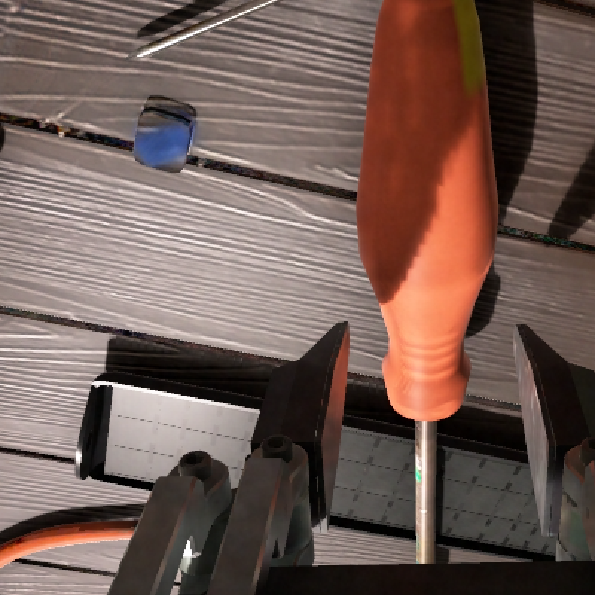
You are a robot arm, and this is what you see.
The distance separating the surface at (26, 558) from the fingertips is 17.8 cm.
